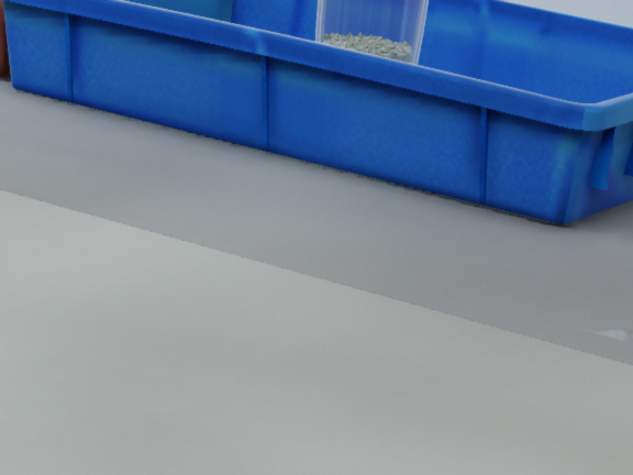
Has the point at (311, 457) got more than 20 inches of space between it and the camera? (Y/N)
Answer:
Y
Is the point at (33, 217) more than 84 inches from where the picture was taken? (Y/N)
Answer:
N
How far is the point at (355, 192) from where the picture was taken? In inches, please. Number only.
Answer:
47.0
Ranking the point at (19, 162) and the point at (45, 267) by distance from the camera, which comes out farther?
Answer:
point at (19, 162)
